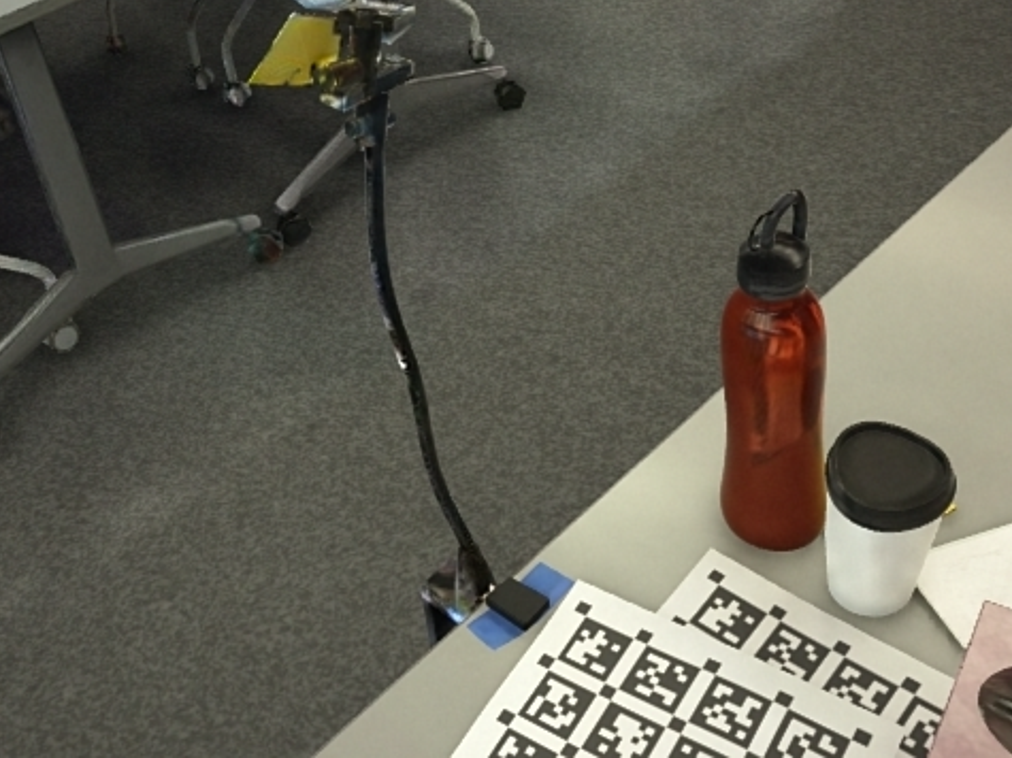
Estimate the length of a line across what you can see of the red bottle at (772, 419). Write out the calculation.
Real span ≈ 6.1 cm
Edges: (726, 419), (822, 419)
Span in the image = 822 - 726 = 96 px
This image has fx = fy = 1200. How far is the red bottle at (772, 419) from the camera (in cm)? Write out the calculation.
Depth = focal length * real span / span in the image = 1200 * 6.1 / 96 = 76.2 cm
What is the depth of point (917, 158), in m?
2.54
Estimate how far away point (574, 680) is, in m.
0.77
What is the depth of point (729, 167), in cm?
260.8
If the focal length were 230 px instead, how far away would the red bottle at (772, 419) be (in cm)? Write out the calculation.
Depth = focal length * real span / span in the image = 230 * 6.1 / 96 = 14.6 cm
